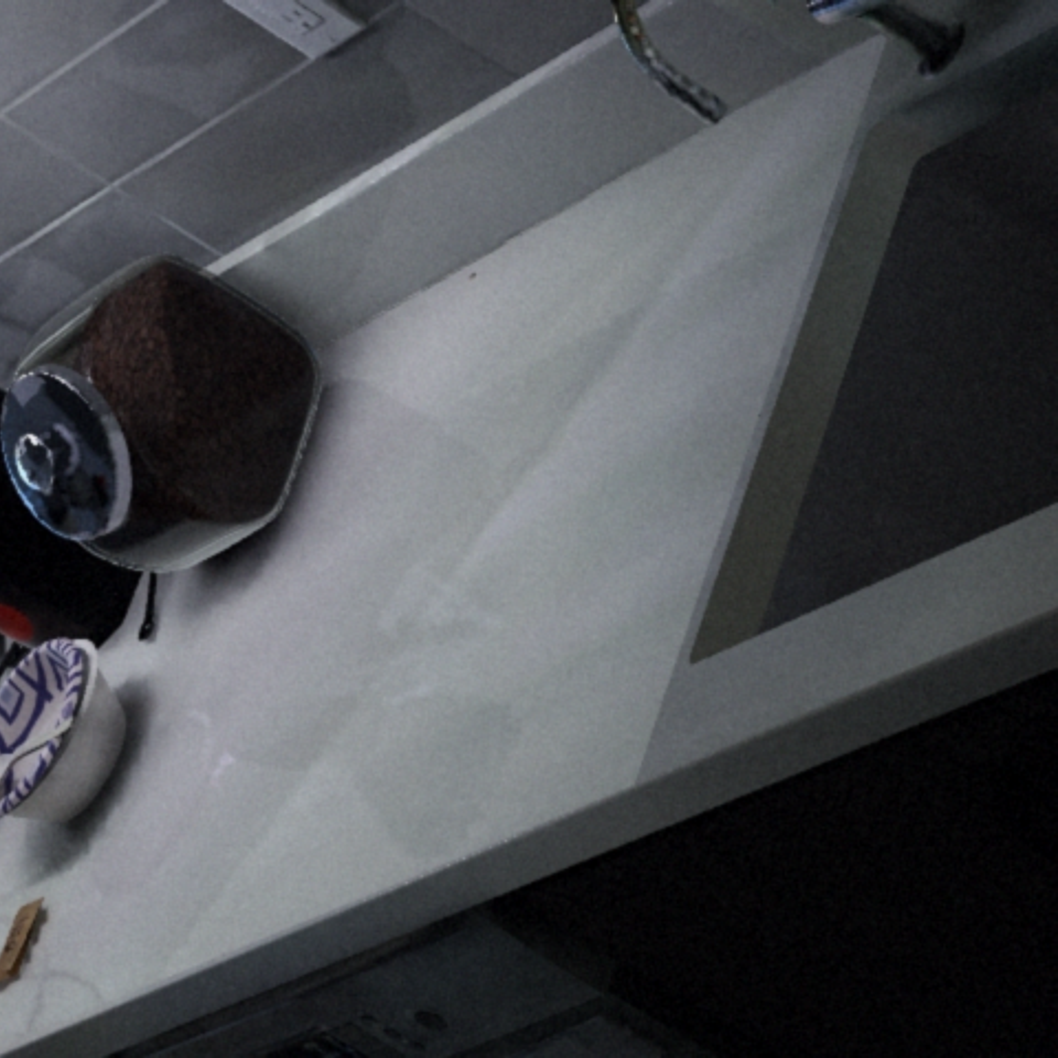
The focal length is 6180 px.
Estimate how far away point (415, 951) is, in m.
3.985
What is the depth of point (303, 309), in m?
4.547
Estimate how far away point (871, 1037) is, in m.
3.915
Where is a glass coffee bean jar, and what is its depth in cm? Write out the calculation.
Pixel: (208, 402)
Edge pixels: (104, 279), (246, 536)
Size in pixels = √((246 − 104)² + (536 − 279)²) = 294 px
True size ≈ 21.2 cm
Distance = focal length × true size / size in pixels = 6180 × 21.2 / 294 = 445.6 cm
